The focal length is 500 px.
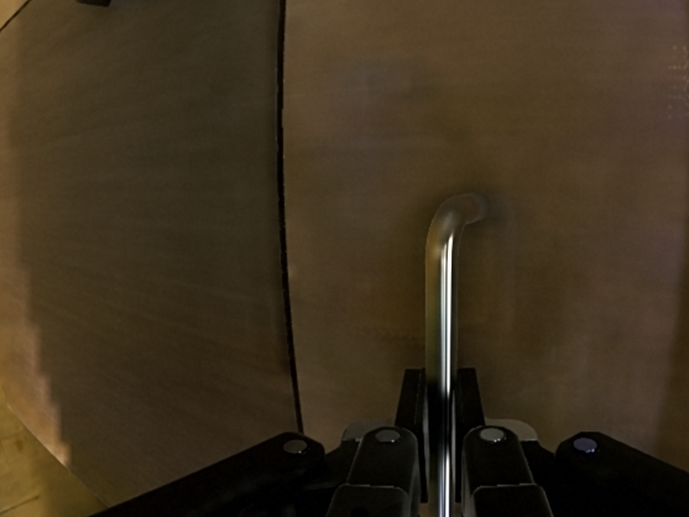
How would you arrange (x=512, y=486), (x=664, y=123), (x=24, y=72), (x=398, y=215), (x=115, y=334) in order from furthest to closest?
1. (x=24, y=72)
2. (x=115, y=334)
3. (x=398, y=215)
4. (x=664, y=123)
5. (x=512, y=486)

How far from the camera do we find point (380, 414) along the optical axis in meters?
0.172

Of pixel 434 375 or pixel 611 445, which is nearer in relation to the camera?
pixel 611 445

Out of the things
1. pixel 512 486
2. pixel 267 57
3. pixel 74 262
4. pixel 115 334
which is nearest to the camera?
pixel 512 486

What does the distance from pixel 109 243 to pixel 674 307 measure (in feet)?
0.906

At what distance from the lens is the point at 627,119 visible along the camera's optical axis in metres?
0.108

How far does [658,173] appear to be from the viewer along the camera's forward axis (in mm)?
106

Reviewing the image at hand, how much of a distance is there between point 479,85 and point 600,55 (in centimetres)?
3.5

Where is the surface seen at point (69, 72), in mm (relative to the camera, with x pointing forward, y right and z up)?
(280, -185, 118)

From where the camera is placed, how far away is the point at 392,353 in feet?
0.538

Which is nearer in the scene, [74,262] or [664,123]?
[664,123]

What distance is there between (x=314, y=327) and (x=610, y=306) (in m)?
0.104

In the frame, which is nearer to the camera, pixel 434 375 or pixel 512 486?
pixel 512 486

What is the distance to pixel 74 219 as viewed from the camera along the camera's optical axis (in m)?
0.297

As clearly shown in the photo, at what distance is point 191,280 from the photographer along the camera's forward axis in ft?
0.739

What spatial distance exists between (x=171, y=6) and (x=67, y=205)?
0.530 feet

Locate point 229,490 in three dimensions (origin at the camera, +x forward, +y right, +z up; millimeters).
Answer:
(82, -22, -41)

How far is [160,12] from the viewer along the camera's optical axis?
0.700 ft

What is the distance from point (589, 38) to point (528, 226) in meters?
0.055

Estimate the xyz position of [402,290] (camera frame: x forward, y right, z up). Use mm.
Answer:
(157, 18, -10)

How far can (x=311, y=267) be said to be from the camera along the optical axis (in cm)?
17.8

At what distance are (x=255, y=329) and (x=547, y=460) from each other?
13.8cm

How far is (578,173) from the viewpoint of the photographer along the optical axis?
118 mm
